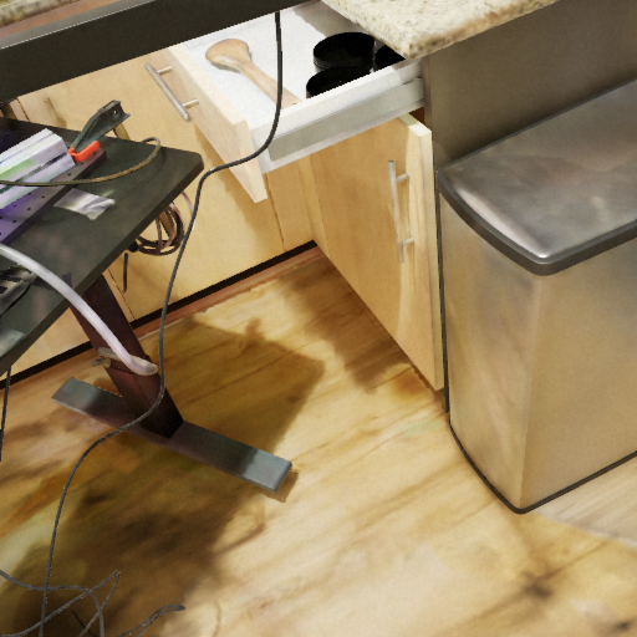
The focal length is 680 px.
| the cabinet door at pixel (401, 268) z distance from camera | 1234 mm |
| which nearer the surface at (604, 256) vs the wooden utensil at pixel (238, 54) | The surface at (604, 256) |
| estimated depth of the surface at (215, 618) | 1228 mm |
